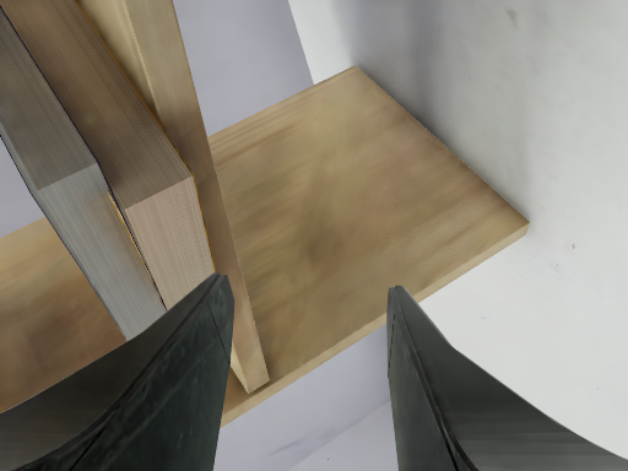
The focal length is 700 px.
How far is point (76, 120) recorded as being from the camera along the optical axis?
0.220 metres

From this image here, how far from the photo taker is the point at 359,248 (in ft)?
1.442

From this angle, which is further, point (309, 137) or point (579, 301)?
point (309, 137)

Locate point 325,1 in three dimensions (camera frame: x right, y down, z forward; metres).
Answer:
(0.009, -0.182, 0.543)

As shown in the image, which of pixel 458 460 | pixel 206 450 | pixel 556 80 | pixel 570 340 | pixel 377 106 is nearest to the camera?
pixel 458 460

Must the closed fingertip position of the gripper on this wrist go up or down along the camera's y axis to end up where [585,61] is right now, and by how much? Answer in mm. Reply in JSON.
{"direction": "up", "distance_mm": 92}

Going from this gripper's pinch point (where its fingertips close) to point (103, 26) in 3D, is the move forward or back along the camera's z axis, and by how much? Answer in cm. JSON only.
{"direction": "forward", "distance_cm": 8.9}

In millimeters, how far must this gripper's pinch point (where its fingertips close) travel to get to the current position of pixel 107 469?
66

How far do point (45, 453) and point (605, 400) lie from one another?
1.541 feet

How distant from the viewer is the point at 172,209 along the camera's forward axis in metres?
0.219

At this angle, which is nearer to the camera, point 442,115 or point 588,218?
point 588,218

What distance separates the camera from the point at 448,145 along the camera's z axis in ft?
1.599

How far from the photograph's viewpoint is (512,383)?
581 millimetres

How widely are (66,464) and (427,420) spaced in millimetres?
42

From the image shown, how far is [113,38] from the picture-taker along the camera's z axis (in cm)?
22.2

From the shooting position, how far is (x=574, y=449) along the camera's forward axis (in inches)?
2.67

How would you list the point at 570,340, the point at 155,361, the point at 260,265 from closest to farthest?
the point at 155,361, the point at 260,265, the point at 570,340

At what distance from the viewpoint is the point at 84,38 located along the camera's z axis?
23.7 centimetres

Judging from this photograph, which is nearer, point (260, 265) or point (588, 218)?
point (588, 218)

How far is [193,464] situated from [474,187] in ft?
1.239

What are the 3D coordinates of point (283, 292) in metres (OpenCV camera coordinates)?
(-0.018, 0.035, 0.423)

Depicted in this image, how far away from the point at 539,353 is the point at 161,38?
40.8 cm

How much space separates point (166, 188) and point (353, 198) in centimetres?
26.6

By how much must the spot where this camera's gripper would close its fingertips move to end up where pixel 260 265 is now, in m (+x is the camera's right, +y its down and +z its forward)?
(-0.031, 0.011, 0.298)

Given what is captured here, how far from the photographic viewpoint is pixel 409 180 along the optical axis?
47.1 centimetres

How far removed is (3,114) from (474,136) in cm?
31.5

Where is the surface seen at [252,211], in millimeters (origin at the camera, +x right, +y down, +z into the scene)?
(-41, -16, 463)
